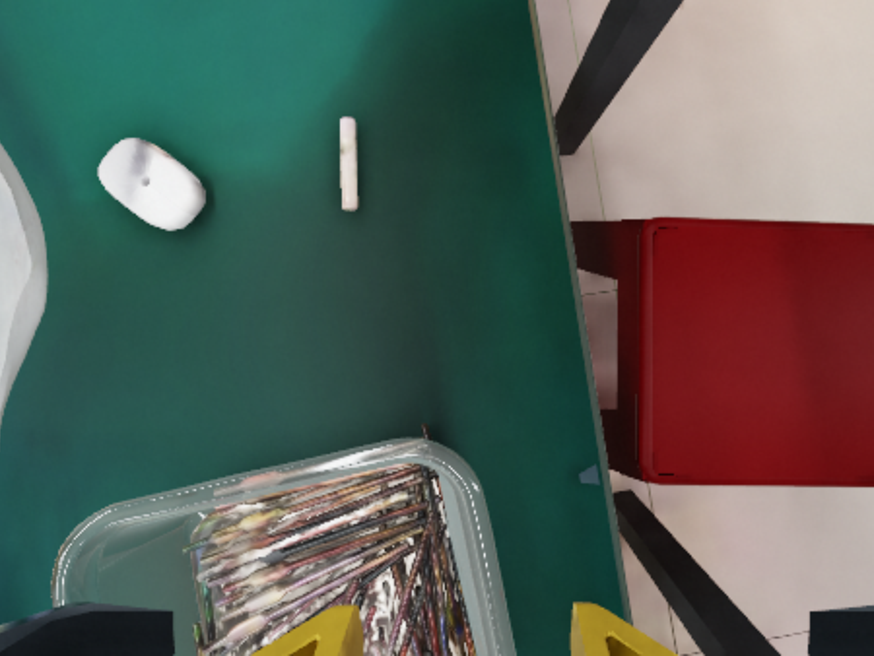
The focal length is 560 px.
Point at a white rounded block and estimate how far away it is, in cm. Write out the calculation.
Position in the image: (131, 169)
Edges: (110, 151), (195, 217)
Size in the image = sqrt((195 - 110)^2 + (217 - 151)^2) = 108 px
Real size ≈ 3.5 cm
Distance from the camera = focal length * real size / size in the image = 560 * 3.5 / 108 = 18.1 cm
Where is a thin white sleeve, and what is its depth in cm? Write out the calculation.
Position in the image: (350, 173)
Edges: (348, 116), (348, 209)
Size in the image = 209 - 116 = 93 px
Real size ≈ 3.3 cm
Distance from the camera = focal length * real size / size in the image = 560 * 3.3 / 93 = 19.9 cm
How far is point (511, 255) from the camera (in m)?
0.205
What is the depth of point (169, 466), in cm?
19.4
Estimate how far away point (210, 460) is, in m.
0.195
